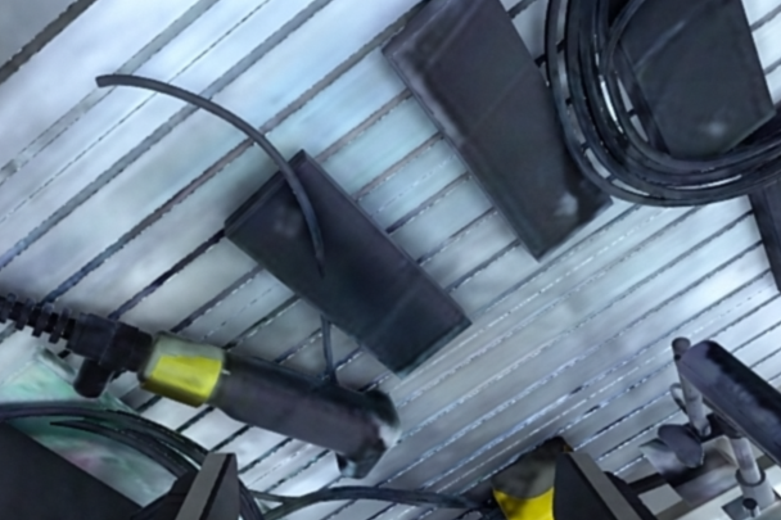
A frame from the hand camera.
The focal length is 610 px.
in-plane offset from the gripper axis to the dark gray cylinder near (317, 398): left: 3 centimeters, down: 6 centimeters
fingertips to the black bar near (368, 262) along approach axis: 19 centimeters
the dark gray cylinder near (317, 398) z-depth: 37 centimeters
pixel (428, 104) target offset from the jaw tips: right: 3 centimeters, up: 11 centimeters, forward: 16 centimeters
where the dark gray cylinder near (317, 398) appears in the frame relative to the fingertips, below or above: above
